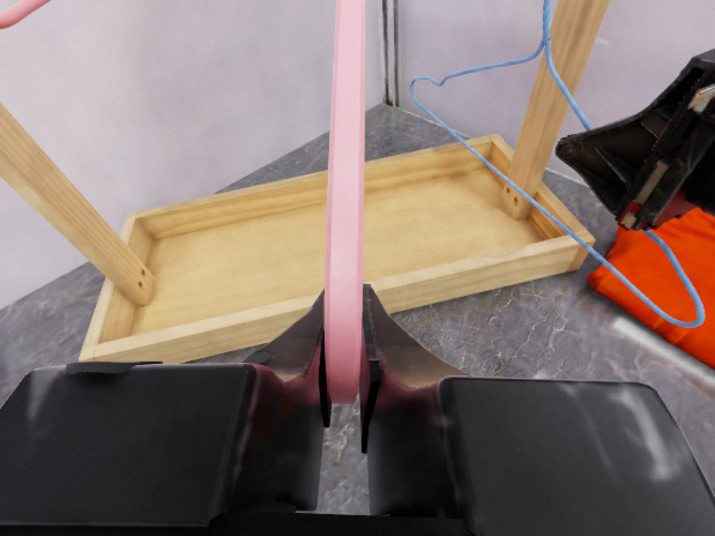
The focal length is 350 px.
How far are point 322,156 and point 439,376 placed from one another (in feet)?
2.05

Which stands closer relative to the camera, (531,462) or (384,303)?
(531,462)

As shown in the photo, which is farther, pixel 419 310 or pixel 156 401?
pixel 419 310

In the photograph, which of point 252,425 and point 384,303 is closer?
point 252,425

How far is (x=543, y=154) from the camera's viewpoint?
1.330 feet

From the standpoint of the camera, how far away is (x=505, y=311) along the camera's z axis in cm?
40.6

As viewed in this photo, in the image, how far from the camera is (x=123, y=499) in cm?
2.6

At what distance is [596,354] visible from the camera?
1.197 ft

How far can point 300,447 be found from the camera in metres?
0.07

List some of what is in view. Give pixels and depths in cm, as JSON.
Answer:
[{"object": "thin blue hanger", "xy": [513, 185], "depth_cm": 36.9}, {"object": "thick pink hanger", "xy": [350, 268], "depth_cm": 6.7}]

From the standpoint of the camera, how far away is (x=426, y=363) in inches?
2.94

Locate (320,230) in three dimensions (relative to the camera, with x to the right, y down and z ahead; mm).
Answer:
(-54, -56, 516)

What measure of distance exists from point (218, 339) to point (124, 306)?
5.79 inches

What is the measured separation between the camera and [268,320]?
0.38 metres

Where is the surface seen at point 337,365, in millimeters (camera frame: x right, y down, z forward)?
(-4, 20, 72)

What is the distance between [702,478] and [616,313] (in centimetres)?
44.6

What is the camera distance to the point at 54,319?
465 millimetres

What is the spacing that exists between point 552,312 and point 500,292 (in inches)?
2.27
